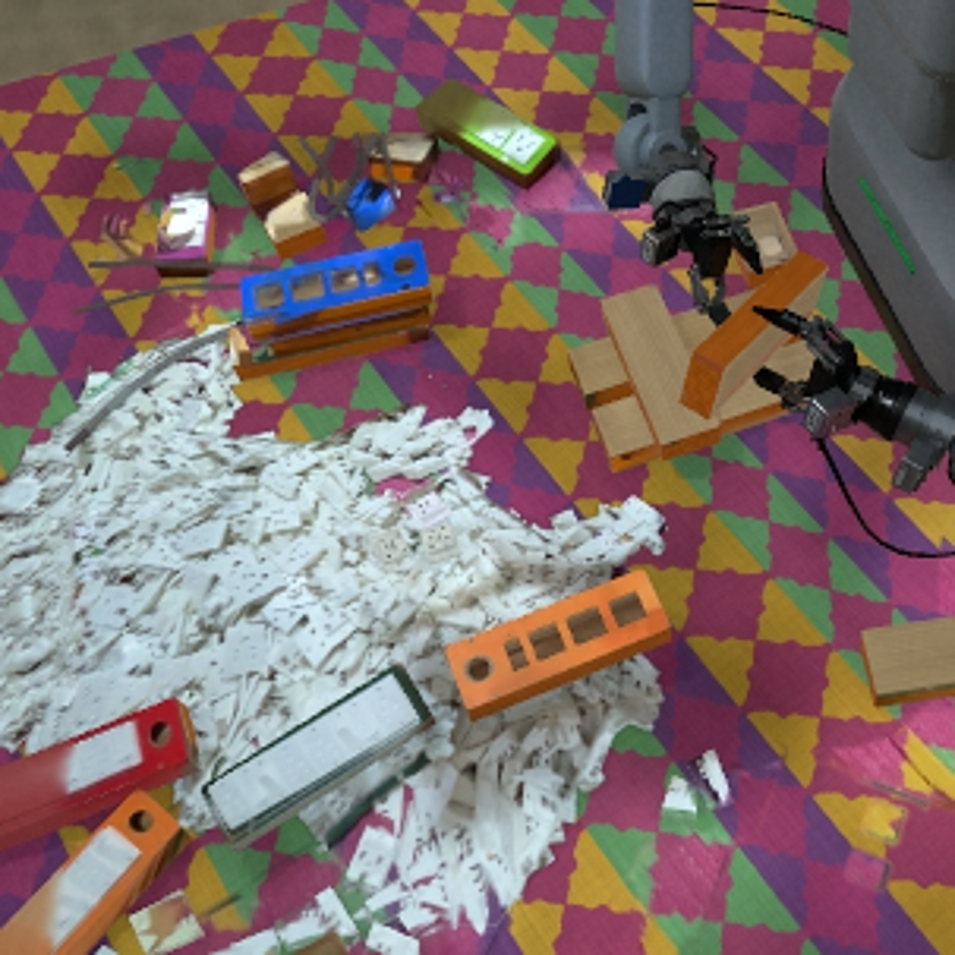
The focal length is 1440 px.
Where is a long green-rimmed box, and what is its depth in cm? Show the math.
Position in the image: (323, 735)
Edge pixels: (214, 821), (418, 693)
Apparent size = sqrt((418 - 214)^2 + (821 - 693)^2) = 241 px
Actual size: about 24.4 cm
Distance from the camera = focal length * actual size / apparent size = 1440 * 24.4 / 241 = 145.8 cm
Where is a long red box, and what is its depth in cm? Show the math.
Position in the image: (159, 739)
Edge pixels: (62, 741), (91, 812)
Apparent size = sqrt((91 - 62)^2 + (812 - 741)^2) = 77 px
Actual size: about 8.4 cm
Distance from the camera = focal length * actual size / apparent size = 1440 * 8.4 / 77 = 157.1 cm
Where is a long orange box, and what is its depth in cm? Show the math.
Position in the image: (70, 918)
Edge pixels: (59, 870), (114, 923)
Apparent size = sqrt((114 - 59)^2 + (923 - 870)^2) = 76 px
Actual size: about 8.1 cm
Distance from the camera = focal length * actual size / apparent size = 1440 * 8.1 / 76 = 153.5 cm
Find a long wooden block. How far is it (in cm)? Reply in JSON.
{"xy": [654, 335], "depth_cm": 183.6}
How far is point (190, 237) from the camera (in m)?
1.997
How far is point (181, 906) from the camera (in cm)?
151.8
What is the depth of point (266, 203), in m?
2.085
